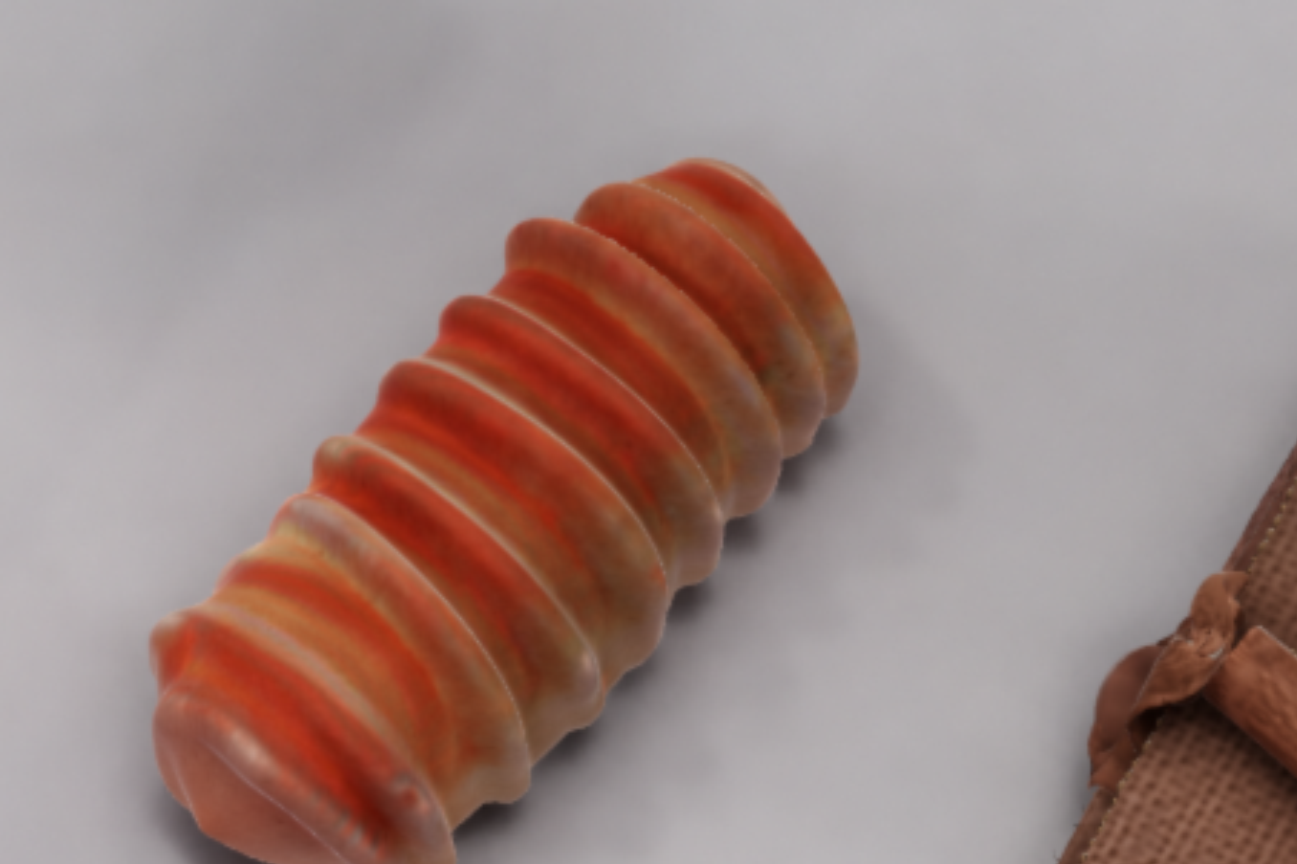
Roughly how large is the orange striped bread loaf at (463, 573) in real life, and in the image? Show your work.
True span ≈ 14.0 cm
Endpoints: (221, 843), (788, 212)
Apparent span = √((788 − 221)² + (843 − 212)²) = 848 px
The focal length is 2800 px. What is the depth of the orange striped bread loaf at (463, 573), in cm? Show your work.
Distance = focal length × true span / apparent span = 2800 × 14.0 / 848 = 46.2 cm
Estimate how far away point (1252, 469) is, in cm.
48.5
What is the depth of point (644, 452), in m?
0.45
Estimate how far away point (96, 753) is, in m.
0.47
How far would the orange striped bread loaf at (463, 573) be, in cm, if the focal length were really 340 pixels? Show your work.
Distance = focal length × true span / apparent span = 340 × 14.0 / 848 = 5.6 cm
